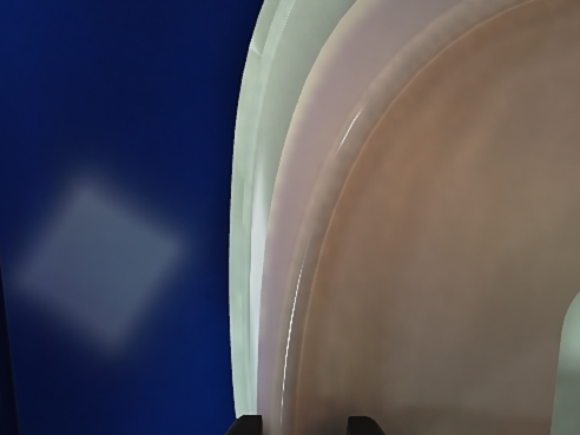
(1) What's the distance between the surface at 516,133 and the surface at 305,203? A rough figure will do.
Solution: Somewhere around 3 cm.
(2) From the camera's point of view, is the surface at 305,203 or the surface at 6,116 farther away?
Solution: The surface at 6,116 is deeper.
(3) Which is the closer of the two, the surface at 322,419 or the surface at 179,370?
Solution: The surface at 322,419, I think.
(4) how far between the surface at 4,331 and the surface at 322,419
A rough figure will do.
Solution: About 8 cm.
